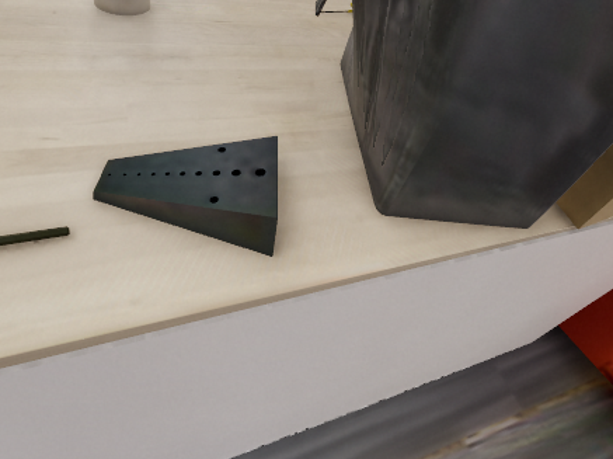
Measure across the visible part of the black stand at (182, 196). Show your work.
Real span ≈ 19.4 cm
Edge pixels: (92, 196), (277, 196)
Span in pixels = 277 - 92 = 185 px
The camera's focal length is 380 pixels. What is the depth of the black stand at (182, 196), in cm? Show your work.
Depth = focal length * real span / span in pixels = 380 * 19.4 / 185 = 39.8 cm
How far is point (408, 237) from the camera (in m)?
0.454
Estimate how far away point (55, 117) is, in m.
0.479
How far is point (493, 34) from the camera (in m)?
0.308
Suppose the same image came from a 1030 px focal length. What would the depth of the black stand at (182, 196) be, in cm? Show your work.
Depth = focal length * real span / span in pixels = 1030 * 19.4 / 185 = 108.0 cm
